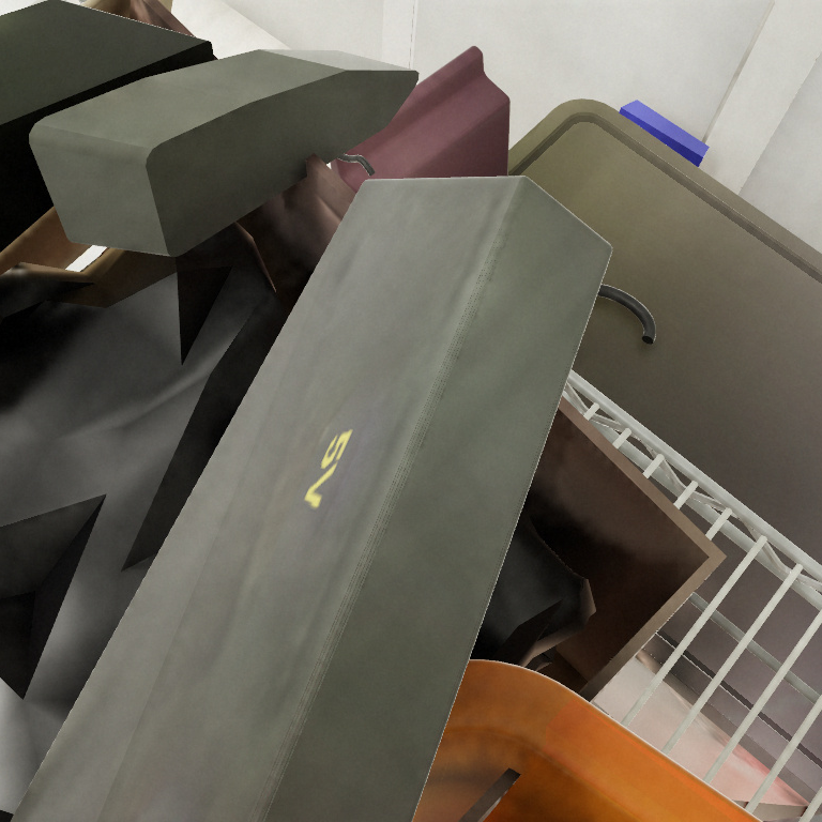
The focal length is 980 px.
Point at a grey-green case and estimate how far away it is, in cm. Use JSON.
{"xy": [234, 148], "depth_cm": 25.4}
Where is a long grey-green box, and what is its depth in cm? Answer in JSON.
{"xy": [192, 708], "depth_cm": 15.8}
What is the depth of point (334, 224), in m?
0.300
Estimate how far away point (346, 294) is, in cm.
21.8
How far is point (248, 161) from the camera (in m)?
0.263
